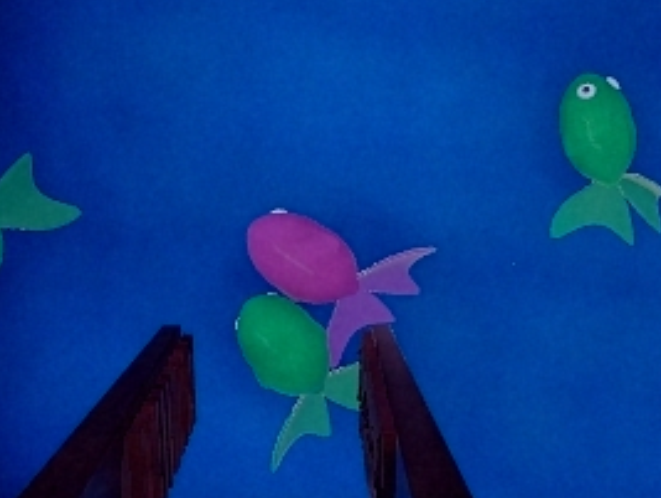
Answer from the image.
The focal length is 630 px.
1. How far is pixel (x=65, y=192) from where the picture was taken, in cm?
around 15.6 cm
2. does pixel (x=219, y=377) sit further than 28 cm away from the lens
nope
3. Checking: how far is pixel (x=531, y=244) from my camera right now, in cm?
around 16.2 cm
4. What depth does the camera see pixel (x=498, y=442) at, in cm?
around 17.5 cm
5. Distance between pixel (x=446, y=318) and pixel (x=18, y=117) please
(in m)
around 0.118 m
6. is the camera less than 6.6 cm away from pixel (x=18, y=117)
nope
